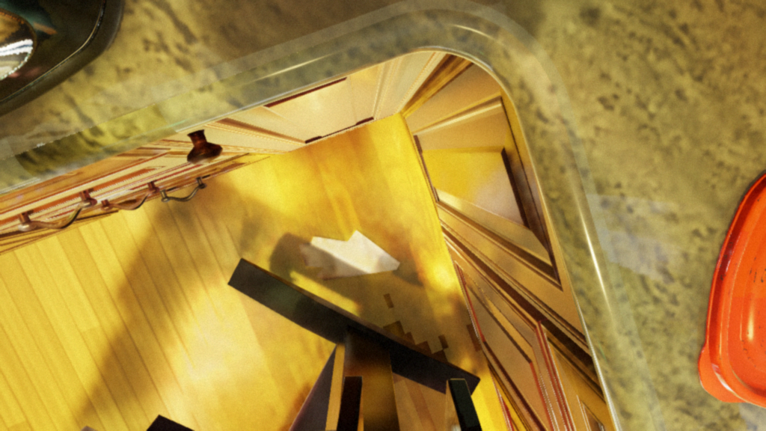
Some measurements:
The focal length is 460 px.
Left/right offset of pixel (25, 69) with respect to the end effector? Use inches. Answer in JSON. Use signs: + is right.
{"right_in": -6.7}
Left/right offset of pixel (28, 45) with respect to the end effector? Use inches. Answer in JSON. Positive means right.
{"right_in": -6.3}
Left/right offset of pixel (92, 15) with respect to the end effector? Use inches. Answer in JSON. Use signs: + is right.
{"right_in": -5.6}
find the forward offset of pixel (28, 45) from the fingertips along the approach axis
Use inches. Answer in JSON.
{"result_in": 1.9}
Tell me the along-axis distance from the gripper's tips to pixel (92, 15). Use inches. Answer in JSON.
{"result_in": 2.8}
